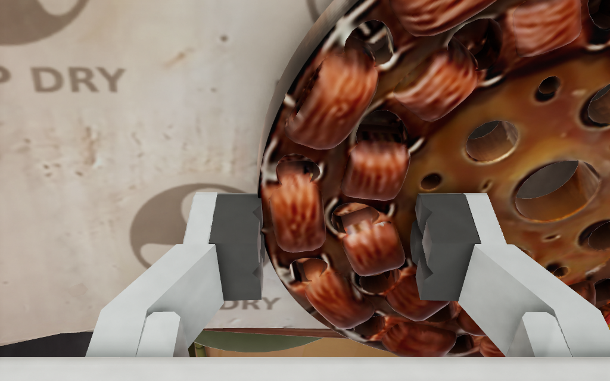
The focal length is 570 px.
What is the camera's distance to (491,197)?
0.415ft

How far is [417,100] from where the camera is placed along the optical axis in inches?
4.11

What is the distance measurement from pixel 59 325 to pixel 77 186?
0.058 metres

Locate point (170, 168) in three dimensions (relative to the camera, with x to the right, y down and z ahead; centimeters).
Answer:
(-3.5, -0.6, 14.8)

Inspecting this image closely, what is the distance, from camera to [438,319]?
0.157 m

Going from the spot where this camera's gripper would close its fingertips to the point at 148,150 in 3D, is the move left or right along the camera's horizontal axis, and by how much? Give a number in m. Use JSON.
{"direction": "left", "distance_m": 0.048}

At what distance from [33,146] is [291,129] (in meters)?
0.071

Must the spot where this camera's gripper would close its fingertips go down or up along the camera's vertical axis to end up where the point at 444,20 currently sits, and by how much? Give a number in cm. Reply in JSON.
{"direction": "up", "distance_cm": 3.2}

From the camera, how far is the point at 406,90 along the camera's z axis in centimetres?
10.3

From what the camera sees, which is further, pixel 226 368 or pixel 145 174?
pixel 145 174

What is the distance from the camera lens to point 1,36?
119mm

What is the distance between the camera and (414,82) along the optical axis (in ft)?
0.335

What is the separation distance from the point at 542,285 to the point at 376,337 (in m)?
0.066

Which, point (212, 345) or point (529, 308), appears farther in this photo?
point (212, 345)

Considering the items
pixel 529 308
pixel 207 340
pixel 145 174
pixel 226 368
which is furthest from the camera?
pixel 207 340

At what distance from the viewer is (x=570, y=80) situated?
107mm

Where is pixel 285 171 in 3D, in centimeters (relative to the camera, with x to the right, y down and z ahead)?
(-0.4, -0.4, 12.0)

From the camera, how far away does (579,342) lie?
0.298 ft

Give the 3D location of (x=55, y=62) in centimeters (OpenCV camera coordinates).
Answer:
(-5.5, -2.8, 12.5)

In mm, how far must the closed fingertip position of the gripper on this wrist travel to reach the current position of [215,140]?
37

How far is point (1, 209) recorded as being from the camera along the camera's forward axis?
14.6cm

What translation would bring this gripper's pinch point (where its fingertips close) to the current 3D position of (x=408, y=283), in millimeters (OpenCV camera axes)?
(18, 19, 12)

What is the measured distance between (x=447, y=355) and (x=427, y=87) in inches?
3.77

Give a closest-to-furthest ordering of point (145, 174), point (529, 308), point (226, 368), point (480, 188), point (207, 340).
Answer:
1. point (226, 368)
2. point (529, 308)
3. point (480, 188)
4. point (145, 174)
5. point (207, 340)

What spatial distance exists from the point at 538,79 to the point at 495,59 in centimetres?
1.0

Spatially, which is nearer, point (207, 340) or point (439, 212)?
point (439, 212)

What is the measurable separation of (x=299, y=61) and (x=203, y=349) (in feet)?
4.990
